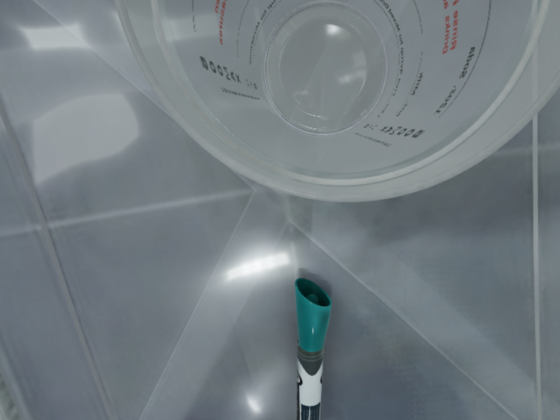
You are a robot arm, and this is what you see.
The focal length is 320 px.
Of point column 242, row 356 and point column 162, row 132, which has the smaller depth?
=> point column 162, row 132
Of point column 331, row 407 and point column 558, row 305, which has the smaller depth?
=> point column 558, row 305
Of point column 274, row 361 and point column 536, row 228, which has the smaller depth?
=> point column 536, row 228
Tell me the distance from the camera to point column 1, row 215. Answer in metres. Number only.
=> 0.189
Based on this photo, what's the distance between point column 162, row 132 and point column 536, row 228? Answer in metres. Number only.
=> 0.216
Taking depth into account, what's the distance between point column 331, row 407 and point column 274, row 361? Answer in metres. Number only.
=> 0.052
I'm wondering how far point column 1, row 215 is from point column 242, row 356. Answer in metres. Number only.
=> 0.163
